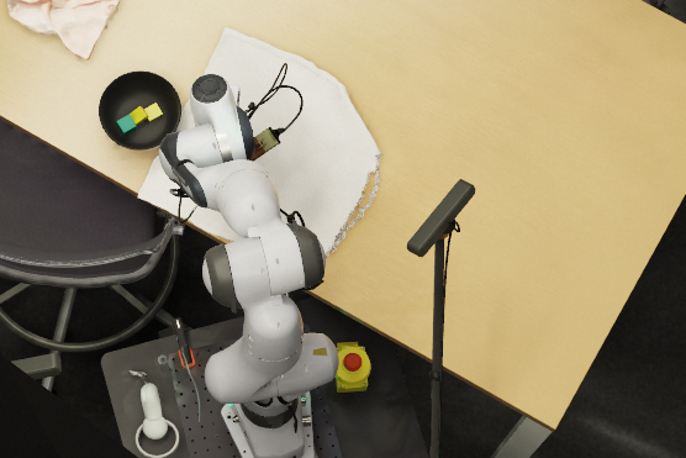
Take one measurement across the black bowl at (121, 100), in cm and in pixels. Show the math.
True size ≈ 16.8 cm
Edges: (111, 138), (168, 81)
Size in pixels = √((168 - 111)² + (138 - 81)²) = 81 px
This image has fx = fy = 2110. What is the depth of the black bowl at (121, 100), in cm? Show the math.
Distance = focal length · true size / size in pixels = 2110 · 16.8 / 81 = 437.6 cm
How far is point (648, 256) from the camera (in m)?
4.359
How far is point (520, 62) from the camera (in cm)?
446.3
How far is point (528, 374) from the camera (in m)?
4.300
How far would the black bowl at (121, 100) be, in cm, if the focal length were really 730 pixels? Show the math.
Distance = focal length · true size / size in pixels = 730 · 16.8 / 81 = 151.4 cm
